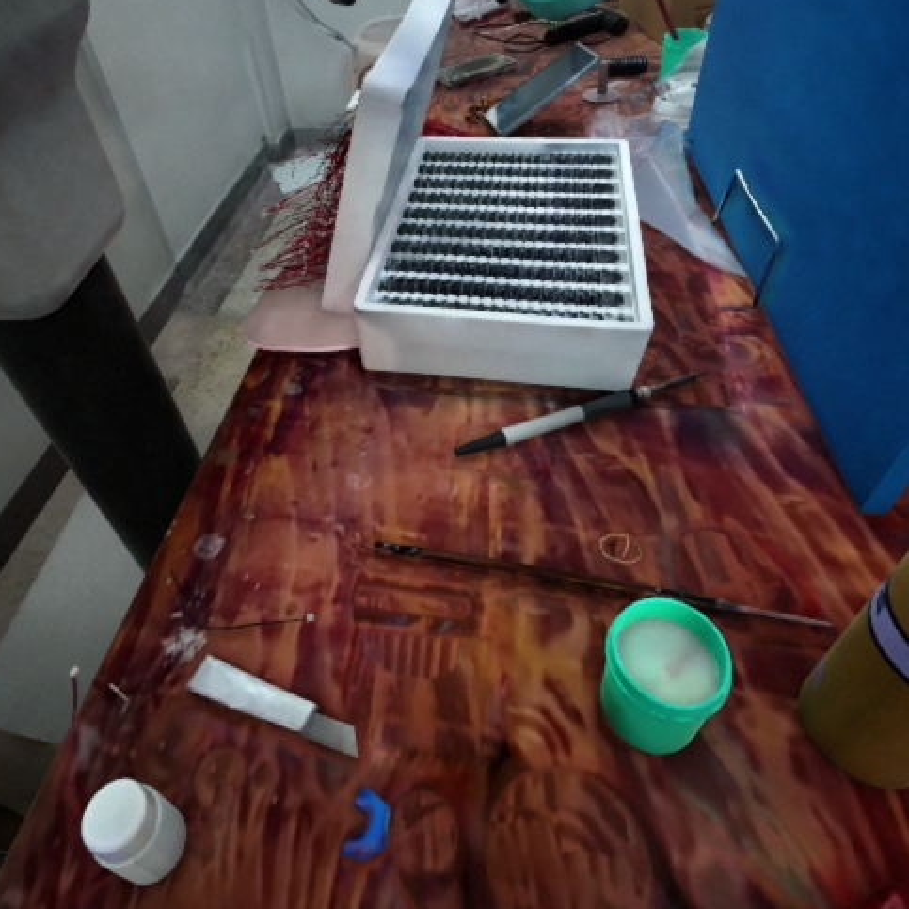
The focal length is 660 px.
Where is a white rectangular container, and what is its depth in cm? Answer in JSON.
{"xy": [522, 221], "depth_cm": 67.7}
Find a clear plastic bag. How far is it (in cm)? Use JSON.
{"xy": [661, 172], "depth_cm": 76.8}
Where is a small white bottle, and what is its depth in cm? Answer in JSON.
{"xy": [174, 825], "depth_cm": 35.4}
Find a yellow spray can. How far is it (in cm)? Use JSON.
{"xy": [896, 704], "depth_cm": 30.4}
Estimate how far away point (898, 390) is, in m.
0.431
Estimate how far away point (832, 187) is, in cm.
51.5
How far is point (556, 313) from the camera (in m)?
0.569
